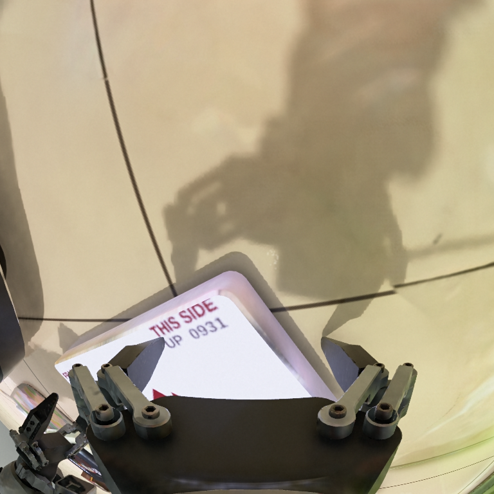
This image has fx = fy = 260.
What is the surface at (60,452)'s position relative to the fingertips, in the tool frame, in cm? Roughly 22.3 centimeters left, 19.0 centimeters down and 1.9 centimeters forward.
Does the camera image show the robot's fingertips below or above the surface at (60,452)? The robot's fingertips appear above the surface at (60,452) in the camera image.
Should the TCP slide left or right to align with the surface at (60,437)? I'd say left.
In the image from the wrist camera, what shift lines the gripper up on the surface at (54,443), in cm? Shift 22.1 centimeters left and 16.9 centimeters down.
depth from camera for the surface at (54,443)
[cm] That's 19.2 centimeters.
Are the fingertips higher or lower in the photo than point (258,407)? In the photo, the fingertips appear higher than point (258,407).
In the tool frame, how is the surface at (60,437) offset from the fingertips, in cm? The fingertips will meet the surface at (60,437) after a gripper-frame move of 22.8 centimeters left, 17.9 centimeters down and 3.7 centimeters forward.
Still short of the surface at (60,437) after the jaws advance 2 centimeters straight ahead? yes
